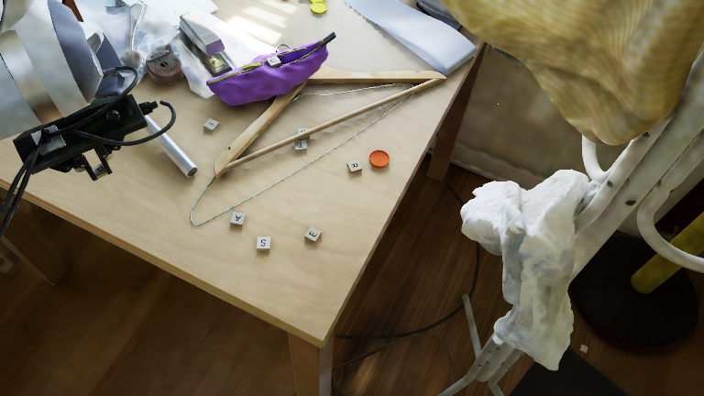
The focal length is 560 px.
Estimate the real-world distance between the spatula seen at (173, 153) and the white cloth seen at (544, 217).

~22.0 inches.

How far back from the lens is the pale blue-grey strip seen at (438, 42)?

~40.0 inches.

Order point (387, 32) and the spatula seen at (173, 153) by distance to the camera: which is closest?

The spatula seen at (173, 153).

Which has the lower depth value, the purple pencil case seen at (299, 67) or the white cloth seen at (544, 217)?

The white cloth.

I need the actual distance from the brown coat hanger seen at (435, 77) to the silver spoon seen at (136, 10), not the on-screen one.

~22.2 inches.

